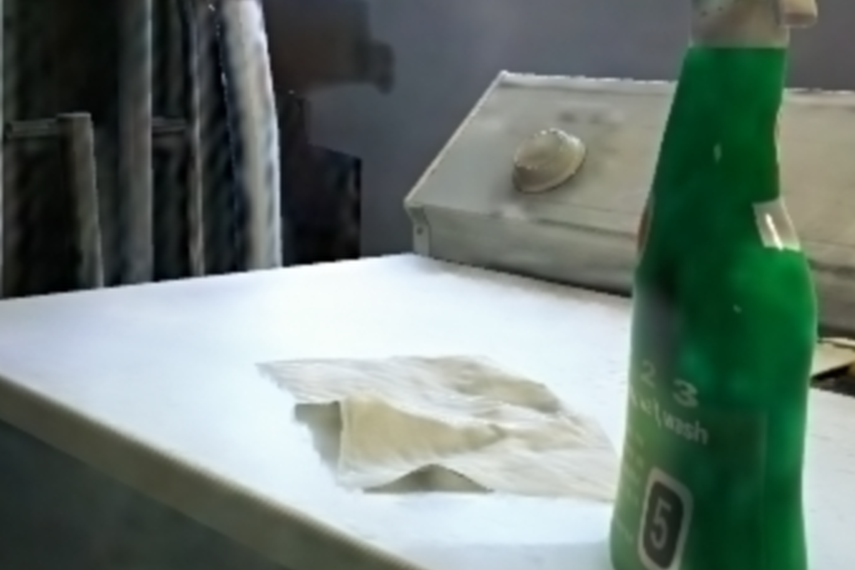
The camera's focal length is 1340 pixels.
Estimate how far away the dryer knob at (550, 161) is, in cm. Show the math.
Real size ≈ 5.6 cm
Edges: (515, 161), (581, 161)
Size in the image = 581 - 515 = 66 px
Depth = focal length × real size / size in the image = 1340 × 5.6 / 66 = 113.7 cm
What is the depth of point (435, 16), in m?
1.740
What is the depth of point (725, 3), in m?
0.457
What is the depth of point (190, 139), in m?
1.434
